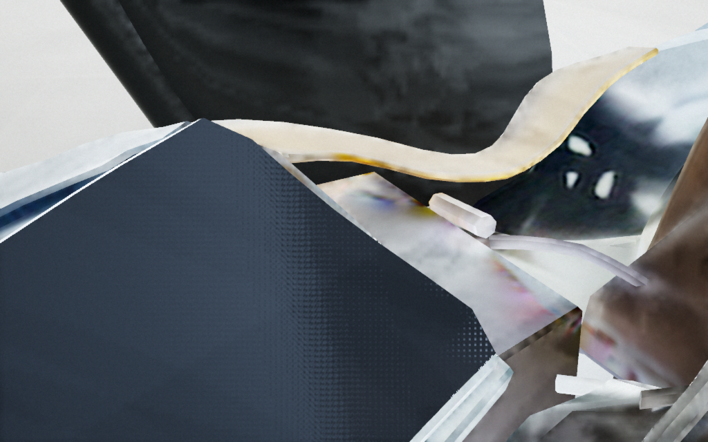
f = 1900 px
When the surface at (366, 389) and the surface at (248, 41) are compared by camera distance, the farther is the surface at (248, 41).
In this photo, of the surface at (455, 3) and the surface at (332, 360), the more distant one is the surface at (455, 3).
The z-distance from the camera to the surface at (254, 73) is 194.9 centimetres.
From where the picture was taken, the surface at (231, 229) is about 30.8 centimetres away.
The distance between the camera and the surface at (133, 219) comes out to 30.2 centimetres.
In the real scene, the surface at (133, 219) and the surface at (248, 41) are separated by 165.4 centimetres, point to point.
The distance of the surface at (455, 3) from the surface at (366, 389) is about 174.3 centimetres.
